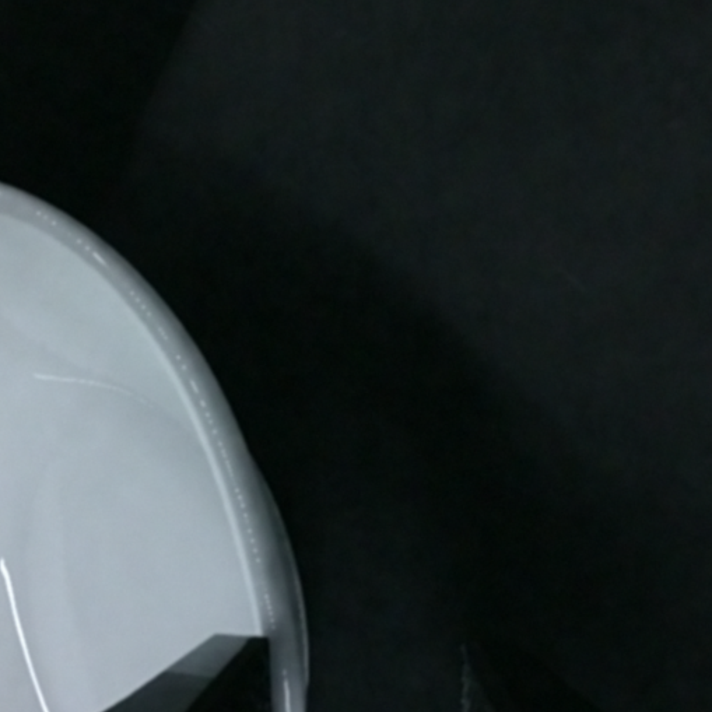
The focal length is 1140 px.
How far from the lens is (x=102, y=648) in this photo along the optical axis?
186 millimetres

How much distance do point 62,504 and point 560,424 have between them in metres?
0.100

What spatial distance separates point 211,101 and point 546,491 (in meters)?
0.076

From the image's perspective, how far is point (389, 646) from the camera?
144mm

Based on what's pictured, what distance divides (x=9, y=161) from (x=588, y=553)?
11.2 centimetres

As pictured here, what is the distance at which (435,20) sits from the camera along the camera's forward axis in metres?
0.135

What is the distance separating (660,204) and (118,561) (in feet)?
0.350

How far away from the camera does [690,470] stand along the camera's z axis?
113 mm

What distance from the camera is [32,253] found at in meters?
0.156

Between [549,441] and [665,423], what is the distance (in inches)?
0.58

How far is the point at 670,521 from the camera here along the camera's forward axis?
11.4cm

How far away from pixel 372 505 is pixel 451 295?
0.030 m

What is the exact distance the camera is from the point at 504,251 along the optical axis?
12.9 centimetres

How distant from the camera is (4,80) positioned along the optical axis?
0.576 feet

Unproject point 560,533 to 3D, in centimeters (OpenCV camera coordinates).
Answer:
(2.3, 2.0, 12.4)

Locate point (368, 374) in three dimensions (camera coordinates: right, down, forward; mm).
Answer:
(2, 2, 145)

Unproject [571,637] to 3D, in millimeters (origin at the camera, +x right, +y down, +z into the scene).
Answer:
(24, 31, 124)

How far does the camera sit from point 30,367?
0.610 feet
